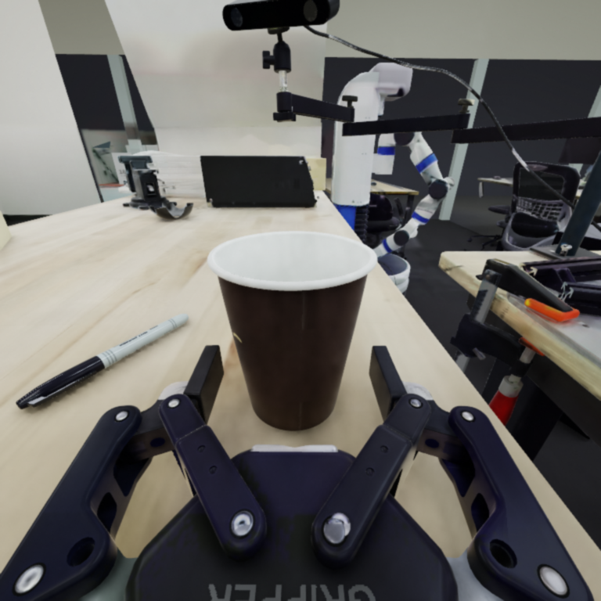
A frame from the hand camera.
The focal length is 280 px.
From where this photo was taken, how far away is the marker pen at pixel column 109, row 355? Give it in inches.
9 inches

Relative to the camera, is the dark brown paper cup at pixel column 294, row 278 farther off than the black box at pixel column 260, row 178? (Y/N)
N

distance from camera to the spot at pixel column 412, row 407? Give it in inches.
4 inches

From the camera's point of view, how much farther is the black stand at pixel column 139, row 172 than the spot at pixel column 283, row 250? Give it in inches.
25 inches

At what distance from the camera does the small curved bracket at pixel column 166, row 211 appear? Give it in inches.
27 inches

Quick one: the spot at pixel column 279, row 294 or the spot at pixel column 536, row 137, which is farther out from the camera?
the spot at pixel column 536, row 137

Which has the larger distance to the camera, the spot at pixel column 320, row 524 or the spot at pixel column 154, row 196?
the spot at pixel column 154, row 196

